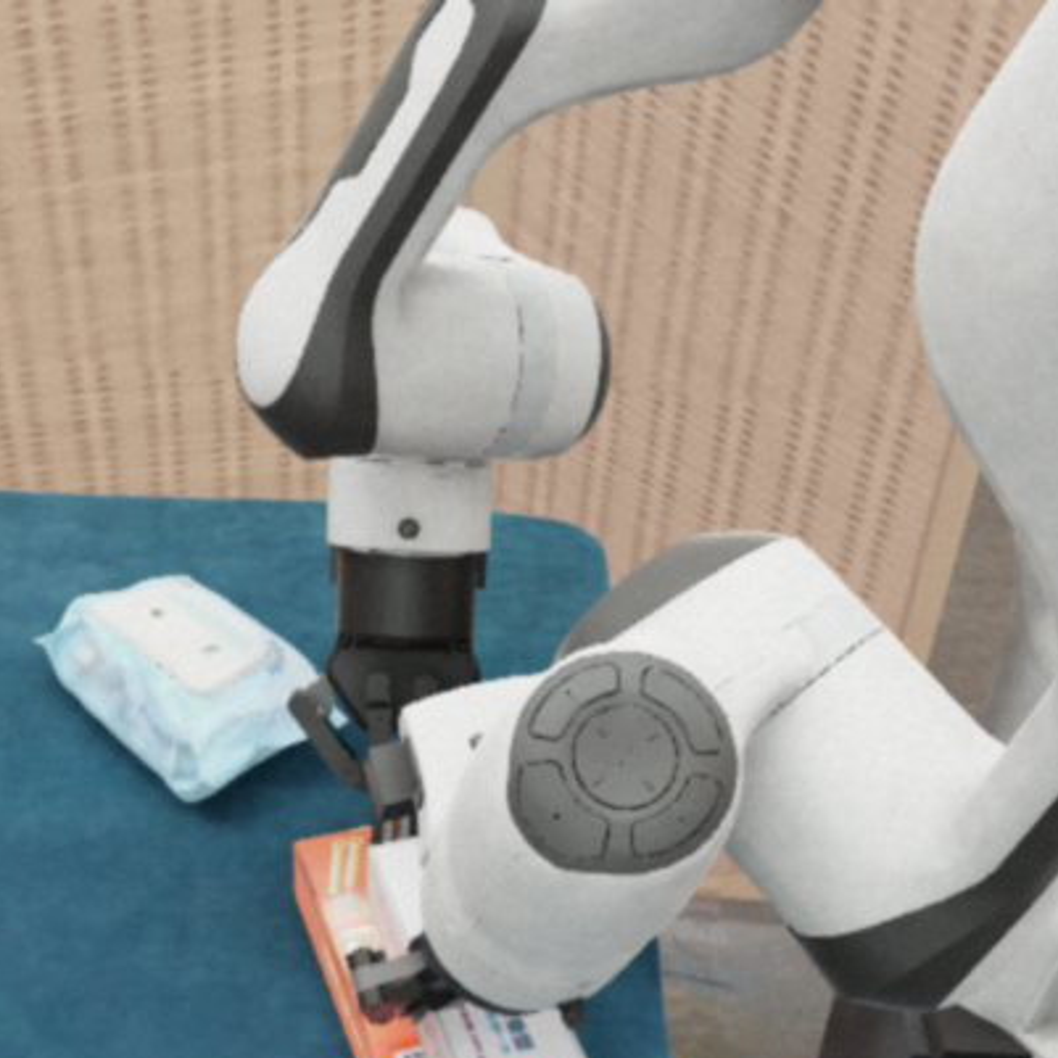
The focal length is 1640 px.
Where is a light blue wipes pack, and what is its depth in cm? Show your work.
Location: (212, 682)
Endpoints: (121, 738), (245, 615)
Size in the image = √((245 - 121)² + (738 - 615)²) = 175 px
True size ≈ 11.1 cm
Distance = focal length × true size / size in the image = 1640 × 11.1 / 175 = 104.0 cm
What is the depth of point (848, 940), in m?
0.541
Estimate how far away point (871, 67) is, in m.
1.344
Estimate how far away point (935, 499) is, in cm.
158.2
